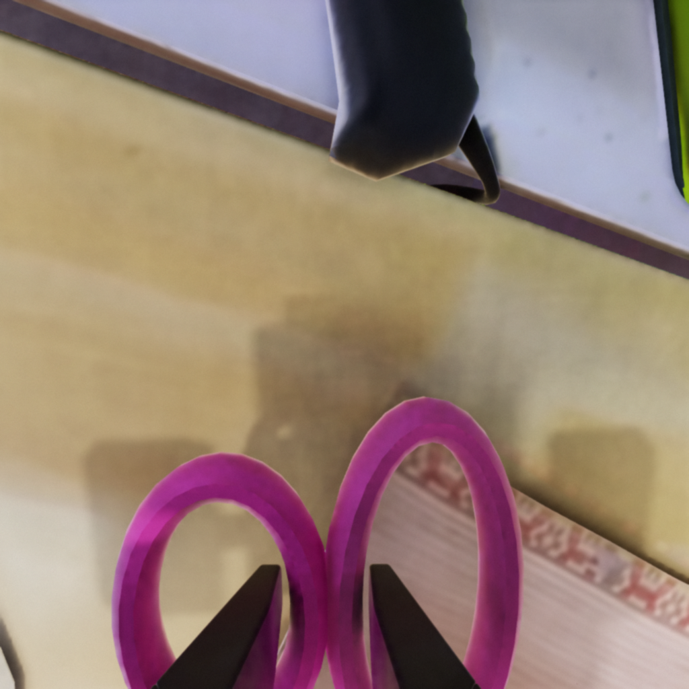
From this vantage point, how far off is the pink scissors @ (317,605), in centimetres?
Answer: I'd estimate 9.4 centimetres.
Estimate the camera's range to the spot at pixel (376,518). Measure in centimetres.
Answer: I'd say 15.9 centimetres.
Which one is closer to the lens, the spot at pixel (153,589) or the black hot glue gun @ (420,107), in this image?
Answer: Closer: the spot at pixel (153,589)
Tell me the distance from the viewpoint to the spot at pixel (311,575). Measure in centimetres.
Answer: 9.2 centimetres or so.
